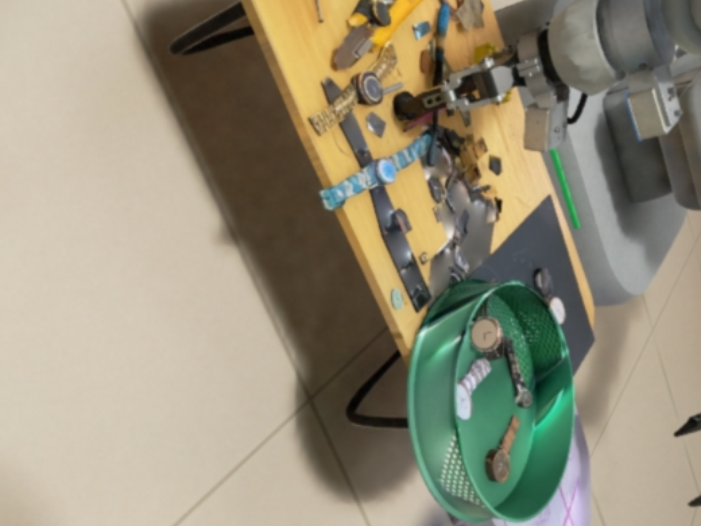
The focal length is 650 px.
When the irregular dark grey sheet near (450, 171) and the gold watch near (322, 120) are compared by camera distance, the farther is the irregular dark grey sheet.
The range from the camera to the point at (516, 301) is 77 centimeters.
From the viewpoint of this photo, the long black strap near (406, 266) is 66 centimeters away.
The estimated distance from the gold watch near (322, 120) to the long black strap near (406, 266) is 17 centimeters.
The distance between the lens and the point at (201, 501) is 75 centimeters.
